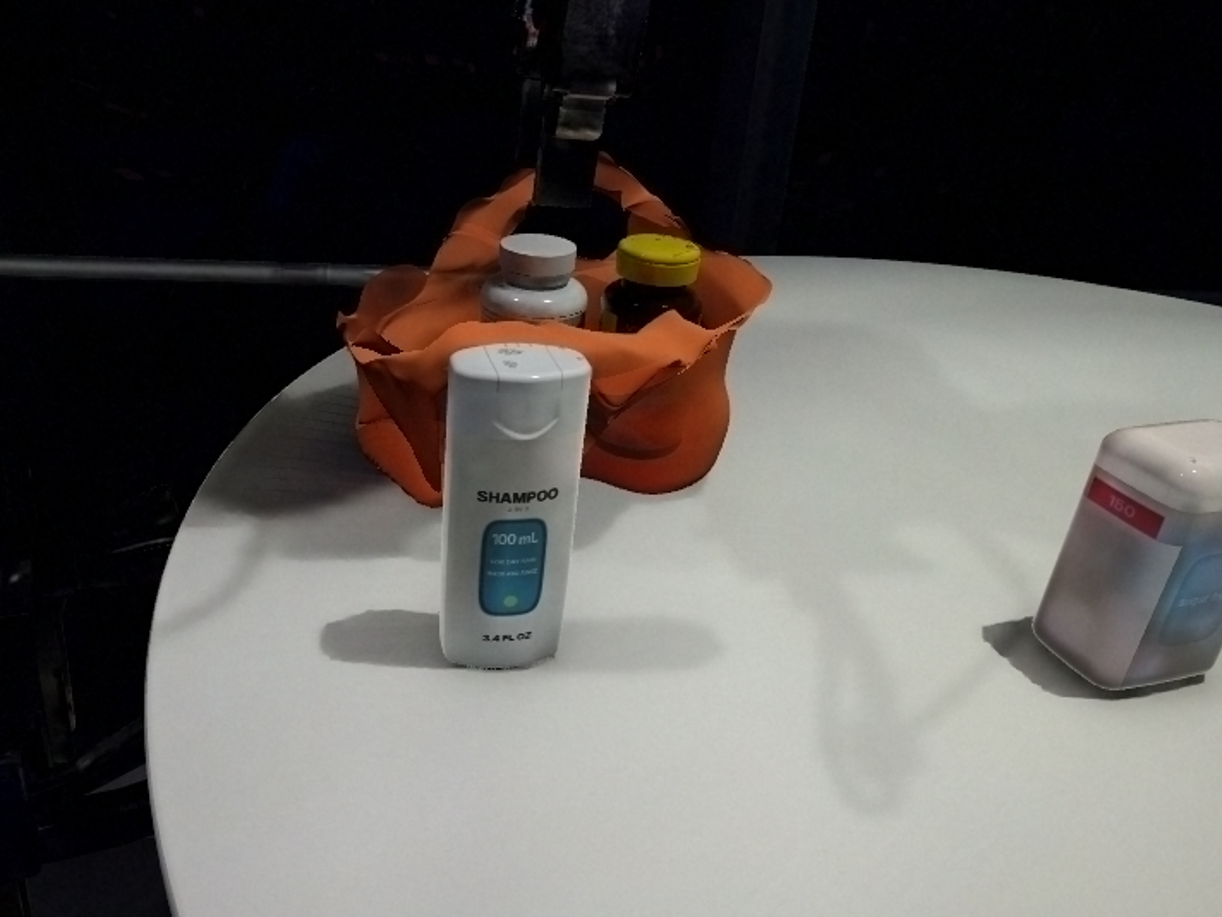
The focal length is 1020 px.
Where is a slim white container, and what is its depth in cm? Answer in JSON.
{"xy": [500, 588], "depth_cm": 35.8}
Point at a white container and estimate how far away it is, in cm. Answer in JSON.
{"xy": [1131, 565], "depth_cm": 35.7}
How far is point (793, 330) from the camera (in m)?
0.709
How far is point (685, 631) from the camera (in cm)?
40.2
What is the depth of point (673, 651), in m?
0.390
